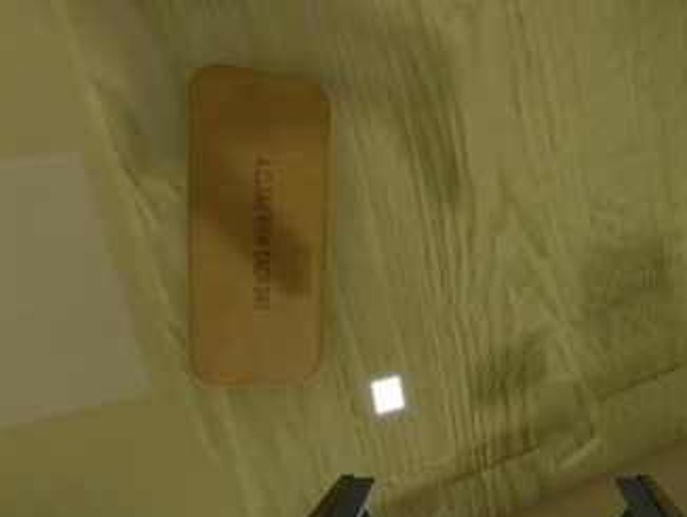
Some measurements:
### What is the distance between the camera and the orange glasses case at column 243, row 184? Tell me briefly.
The orange glasses case at column 243, row 184 sits about 265mm away.

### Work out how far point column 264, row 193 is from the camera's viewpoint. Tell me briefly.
265mm, roughly.

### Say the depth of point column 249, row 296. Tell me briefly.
Estimated at 272mm.

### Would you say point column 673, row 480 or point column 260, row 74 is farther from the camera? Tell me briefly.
That would be point column 673, row 480.

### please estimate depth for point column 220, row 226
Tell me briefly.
Somewhere near 267mm.

